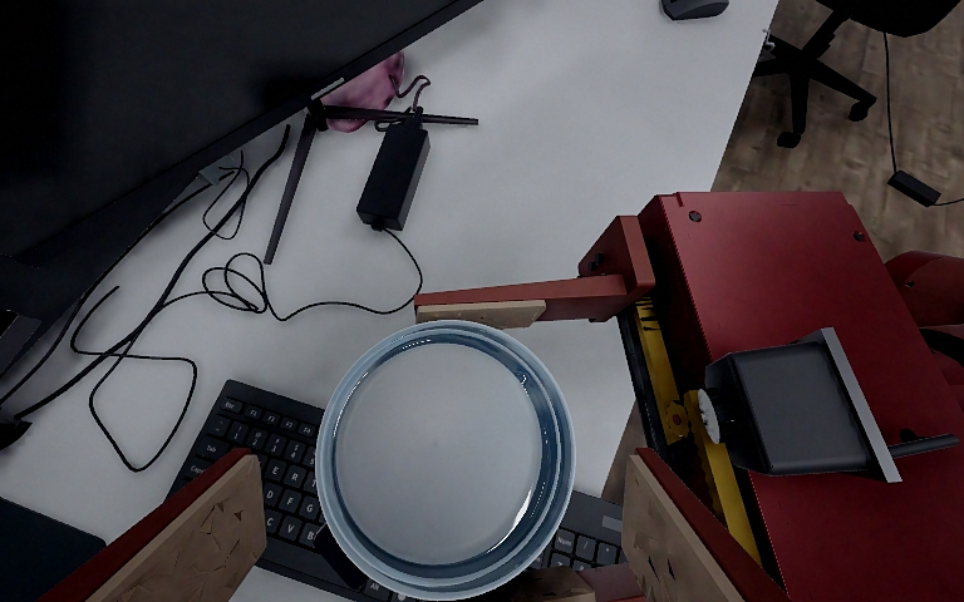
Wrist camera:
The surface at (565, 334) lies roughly 35 centimetres from the fingertips.
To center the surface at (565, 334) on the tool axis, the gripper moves 10 centimetres to the right and 5 centimetres down.
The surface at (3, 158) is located 40 centimetres from the end effector's fingertips.
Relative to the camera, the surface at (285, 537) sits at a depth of 33 centimetres.
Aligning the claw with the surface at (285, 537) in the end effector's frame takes 16 centimetres to the left and 20 centimetres down.
